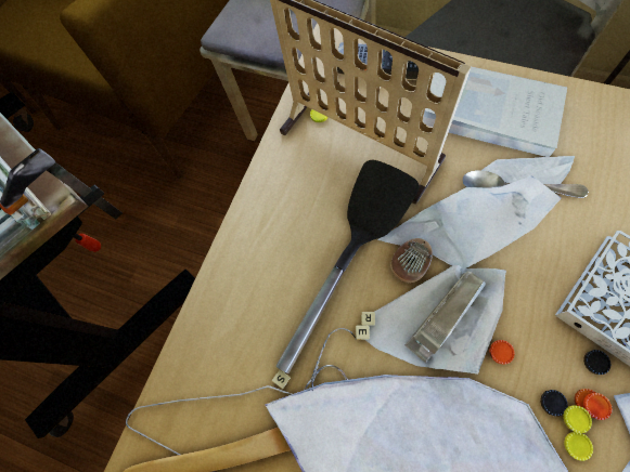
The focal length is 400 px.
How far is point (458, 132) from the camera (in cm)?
67.6
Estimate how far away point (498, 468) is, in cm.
48.5
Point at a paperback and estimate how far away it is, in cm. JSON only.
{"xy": [499, 110], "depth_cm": 66.3}
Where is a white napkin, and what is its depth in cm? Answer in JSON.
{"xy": [515, 208], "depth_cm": 56.8}
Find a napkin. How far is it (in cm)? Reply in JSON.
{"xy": [543, 165], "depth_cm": 64.7}
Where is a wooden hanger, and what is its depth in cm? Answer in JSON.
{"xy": [259, 447], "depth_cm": 51.8}
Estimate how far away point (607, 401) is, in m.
0.518
